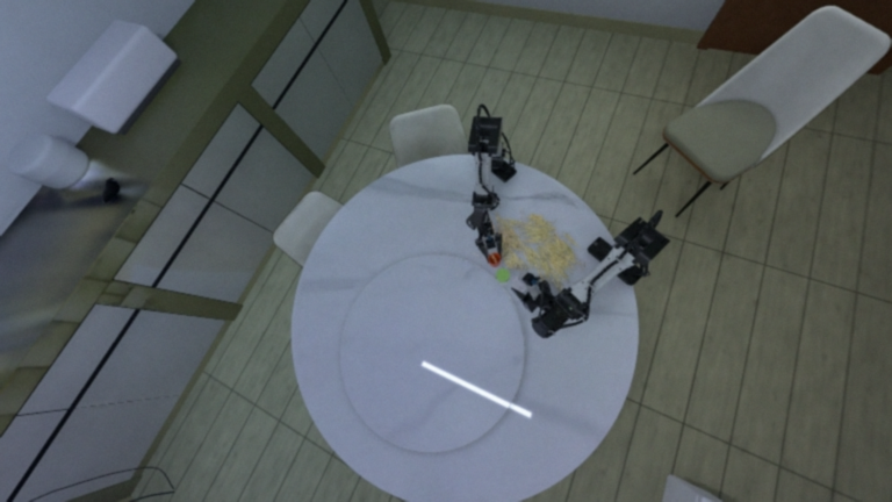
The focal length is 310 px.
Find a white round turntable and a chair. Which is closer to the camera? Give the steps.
White round turntable: pixel (441, 374), depth ≈ 111.5 cm
Chair: pixel (826, 50), depth ≈ 127.7 cm
Compare the depths: 111.5 < 127.7
Closer to the camera: white round turntable
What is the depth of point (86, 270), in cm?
138.7
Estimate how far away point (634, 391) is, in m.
1.67
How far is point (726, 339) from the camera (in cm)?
167.6
